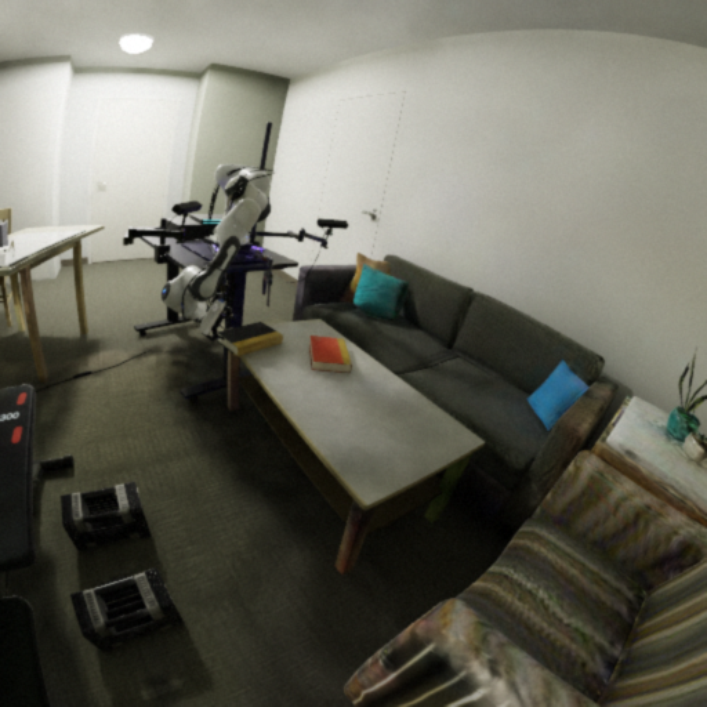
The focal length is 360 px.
Input: Please identify which of the teal pillow seen at (x=370, y=297) and the blue pillow seen at (x=550, y=391) is nearest the camera.
Output: The blue pillow.
Input: How far is the surface at (x=380, y=227) beyond the surface at (x=203, y=354) as seen from the camera (meters)?
Output: 0.5m.
Input: Verify: the surface at (x=435, y=595) has smaller depth from the camera than the red book seen at (x=330, y=354).
Output: Yes.
Input: distance camera the surface at (x=645, y=367)
Report lengths in meters.
Output: 1.3m.
Input: how far between the red book seen at (x=330, y=354) and the blue pillow seen at (x=550, y=391)
Report lengths in meters.
Output: 1.0m.
